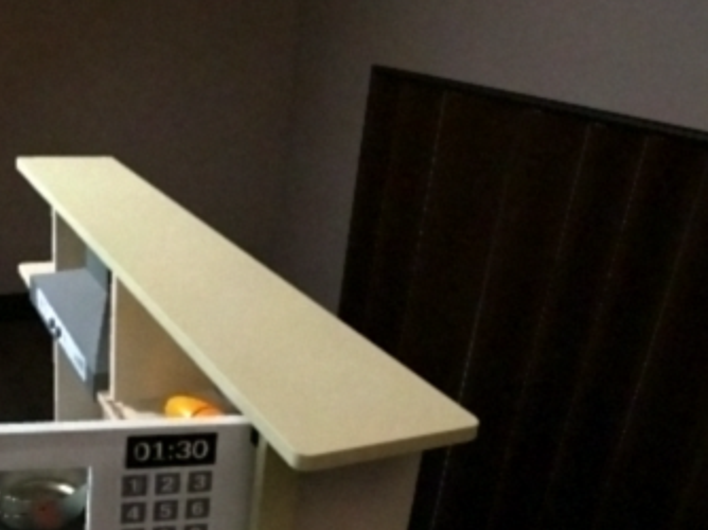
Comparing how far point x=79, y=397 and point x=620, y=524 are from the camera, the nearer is point x=79, y=397.
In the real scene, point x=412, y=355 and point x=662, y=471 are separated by 0.5 m, point to point.
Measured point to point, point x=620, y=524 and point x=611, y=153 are 0.6 m apart.
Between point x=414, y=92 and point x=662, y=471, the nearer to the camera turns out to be point x=662, y=471.
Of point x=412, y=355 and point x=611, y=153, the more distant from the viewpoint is point x=412, y=355.
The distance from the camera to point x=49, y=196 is 0.8 m.
